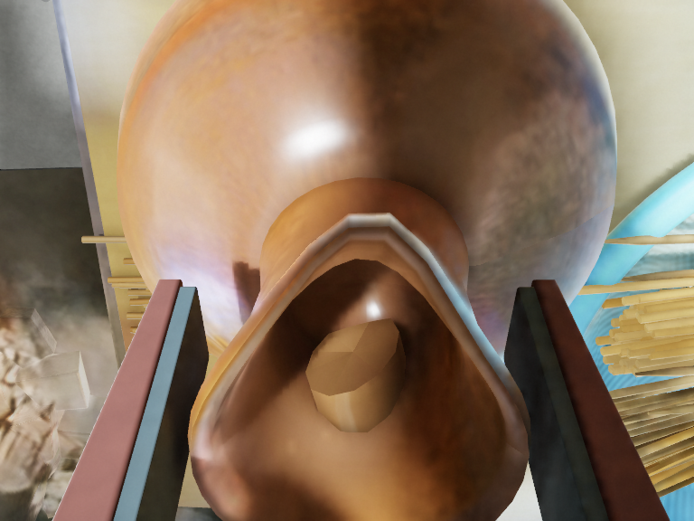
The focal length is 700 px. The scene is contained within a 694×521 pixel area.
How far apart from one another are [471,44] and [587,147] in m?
0.039

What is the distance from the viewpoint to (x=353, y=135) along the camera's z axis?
0.476ft

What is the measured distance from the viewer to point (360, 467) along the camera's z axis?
136 millimetres

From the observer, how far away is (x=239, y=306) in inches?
6.66

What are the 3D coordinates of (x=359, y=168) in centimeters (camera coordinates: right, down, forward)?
(0.3, -1.9, 14.5)

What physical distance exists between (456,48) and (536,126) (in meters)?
0.025

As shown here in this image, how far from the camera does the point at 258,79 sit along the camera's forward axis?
5.80 inches

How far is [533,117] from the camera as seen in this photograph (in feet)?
0.501

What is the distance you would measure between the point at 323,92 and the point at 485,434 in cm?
7.5

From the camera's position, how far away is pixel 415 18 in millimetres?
145

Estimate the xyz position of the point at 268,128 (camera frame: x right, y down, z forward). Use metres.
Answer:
(-0.017, -0.028, 0.148)

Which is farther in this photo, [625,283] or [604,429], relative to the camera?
[625,283]

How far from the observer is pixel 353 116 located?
0.145 meters

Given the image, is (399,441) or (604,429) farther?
(399,441)

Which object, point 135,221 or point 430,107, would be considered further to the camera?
point 135,221

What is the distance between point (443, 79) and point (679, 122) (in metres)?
0.275

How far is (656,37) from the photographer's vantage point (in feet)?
1.129
